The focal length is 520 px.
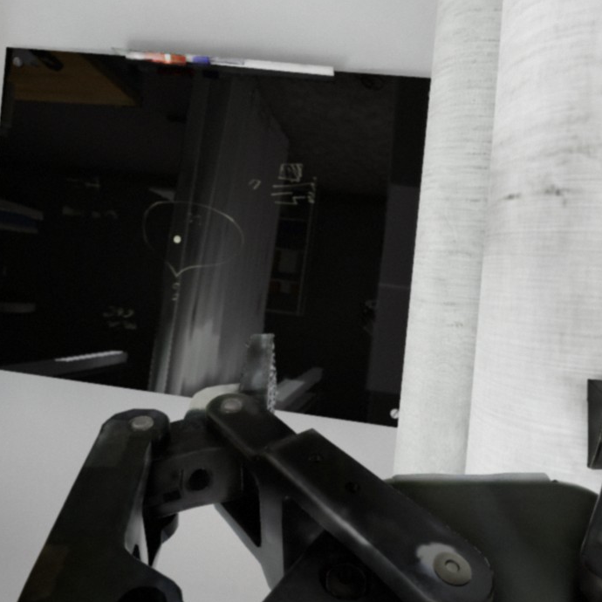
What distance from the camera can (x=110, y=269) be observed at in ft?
4.605

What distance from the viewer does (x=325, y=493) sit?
0.082 meters

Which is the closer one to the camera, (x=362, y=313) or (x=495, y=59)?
(x=495, y=59)

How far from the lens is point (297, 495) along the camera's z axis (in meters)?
0.086

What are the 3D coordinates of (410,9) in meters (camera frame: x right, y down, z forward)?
(0.284, -0.756, 1.333)

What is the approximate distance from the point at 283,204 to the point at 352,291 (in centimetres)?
28.7

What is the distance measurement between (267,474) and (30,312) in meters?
1.536

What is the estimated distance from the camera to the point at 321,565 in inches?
3.09

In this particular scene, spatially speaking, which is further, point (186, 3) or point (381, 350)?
point (186, 3)

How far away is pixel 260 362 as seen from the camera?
0.138 metres

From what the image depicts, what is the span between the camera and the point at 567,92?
0.130 m

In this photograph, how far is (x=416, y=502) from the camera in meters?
0.090

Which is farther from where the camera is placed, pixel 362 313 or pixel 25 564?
pixel 25 564

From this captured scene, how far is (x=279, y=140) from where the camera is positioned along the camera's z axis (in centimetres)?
134.0

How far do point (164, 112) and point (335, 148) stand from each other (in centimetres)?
47.4

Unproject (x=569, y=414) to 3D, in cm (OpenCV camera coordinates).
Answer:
(6.8, 2.9, 13.1)

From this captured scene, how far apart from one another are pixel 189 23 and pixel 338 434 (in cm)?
118.6

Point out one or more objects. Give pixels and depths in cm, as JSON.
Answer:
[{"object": "red white marker", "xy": [148, 57], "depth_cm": 134.0}]
